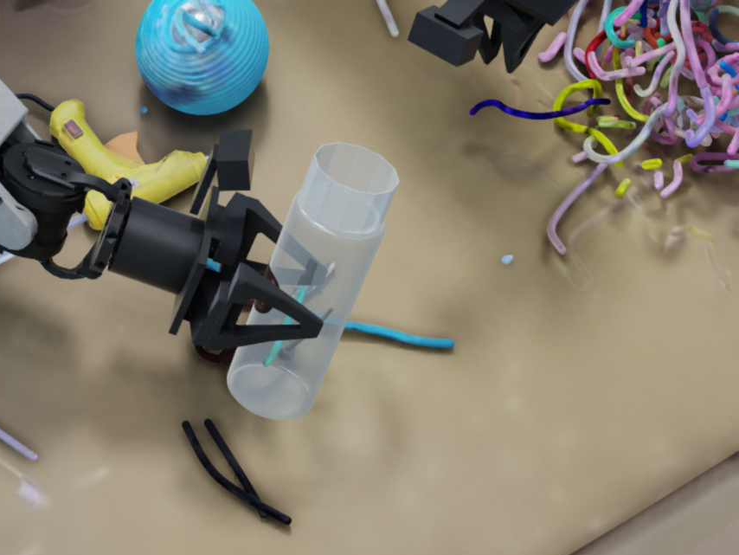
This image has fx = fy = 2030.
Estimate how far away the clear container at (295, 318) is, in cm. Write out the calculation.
Physical span ≈ 21.3 cm
Edge pixels: (256, 414), (366, 149)
Span in pixels = √((366 - 256)² + (414 - 149)²) = 287 px
Distance = focal length × physical span / span in pixels = 2030 × 21.3 / 287 = 150.7 cm
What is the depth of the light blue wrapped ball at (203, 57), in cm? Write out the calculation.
Physical span ≈ 10.2 cm
Edge pixels: (136, 57), (268, 57)
Span in pixels = 268 - 136 = 132 px
Distance = focal length × physical span / span in pixels = 2030 × 10.2 / 132 = 156.9 cm
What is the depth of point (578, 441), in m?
1.547
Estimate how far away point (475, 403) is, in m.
1.555
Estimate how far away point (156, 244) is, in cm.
142.9
